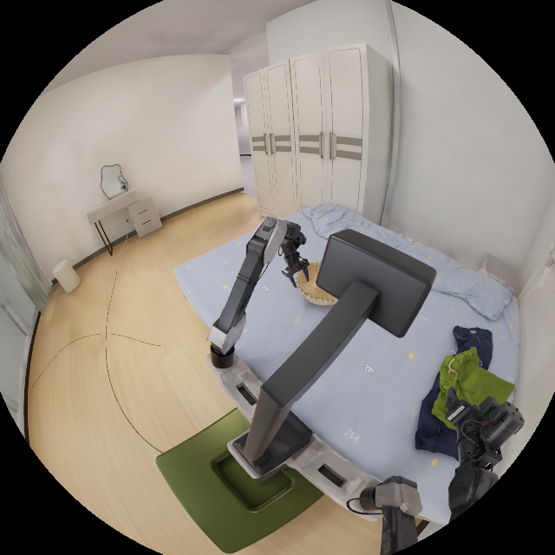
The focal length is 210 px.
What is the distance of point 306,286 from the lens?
3.328 ft

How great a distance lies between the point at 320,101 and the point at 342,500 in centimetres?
231.0

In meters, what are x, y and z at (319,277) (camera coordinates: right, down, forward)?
(0.062, 0.001, 0.299)

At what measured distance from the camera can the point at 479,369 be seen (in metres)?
0.476

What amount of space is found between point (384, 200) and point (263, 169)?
4.805 ft

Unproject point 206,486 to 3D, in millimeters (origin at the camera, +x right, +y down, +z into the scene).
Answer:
(-267, 790, 457)

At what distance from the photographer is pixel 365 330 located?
79.6 centimetres

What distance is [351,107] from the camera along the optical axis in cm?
113.8

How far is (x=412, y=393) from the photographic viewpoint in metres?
0.554

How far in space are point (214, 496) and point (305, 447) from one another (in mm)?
471

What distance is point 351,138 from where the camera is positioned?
1.306 meters

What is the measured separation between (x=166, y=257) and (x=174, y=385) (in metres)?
1.645

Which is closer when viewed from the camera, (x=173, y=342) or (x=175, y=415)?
(x=175, y=415)

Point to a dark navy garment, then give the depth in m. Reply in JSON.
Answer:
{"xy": [437, 439], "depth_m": 0.373}

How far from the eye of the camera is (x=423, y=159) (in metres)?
1.304

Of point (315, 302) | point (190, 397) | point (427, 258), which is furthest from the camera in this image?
point (427, 258)

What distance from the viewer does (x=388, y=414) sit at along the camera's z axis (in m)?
0.516

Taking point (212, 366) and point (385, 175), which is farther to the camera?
point (385, 175)

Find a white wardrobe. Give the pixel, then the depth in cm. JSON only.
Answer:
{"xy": [310, 75], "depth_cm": 116.5}
